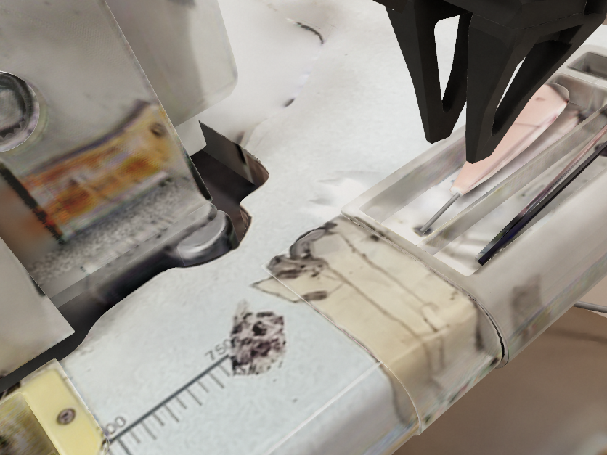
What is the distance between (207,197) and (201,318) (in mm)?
74

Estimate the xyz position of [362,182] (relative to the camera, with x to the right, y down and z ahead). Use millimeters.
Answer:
(29, -22, 353)

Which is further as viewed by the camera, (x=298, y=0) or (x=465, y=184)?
(x=298, y=0)

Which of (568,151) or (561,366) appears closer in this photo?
(568,151)

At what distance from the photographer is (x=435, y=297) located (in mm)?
285

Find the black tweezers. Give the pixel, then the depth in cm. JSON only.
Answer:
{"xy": [529, 212], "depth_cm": 32.2}

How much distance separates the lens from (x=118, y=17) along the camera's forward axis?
0.303 m

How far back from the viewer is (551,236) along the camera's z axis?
0.976ft

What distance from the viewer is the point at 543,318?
11.42 inches

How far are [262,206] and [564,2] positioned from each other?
0.534ft

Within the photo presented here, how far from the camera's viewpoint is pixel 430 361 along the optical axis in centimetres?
26.8

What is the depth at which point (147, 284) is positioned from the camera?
0.328 m

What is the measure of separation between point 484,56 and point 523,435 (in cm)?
53.6

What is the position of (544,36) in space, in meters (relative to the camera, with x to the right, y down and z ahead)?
(0.096, -0.076, 0.288)

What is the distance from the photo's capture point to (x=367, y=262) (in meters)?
0.308

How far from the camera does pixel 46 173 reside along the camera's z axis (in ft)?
0.987

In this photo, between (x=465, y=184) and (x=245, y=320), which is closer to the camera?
(x=245, y=320)

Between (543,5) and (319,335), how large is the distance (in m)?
0.147
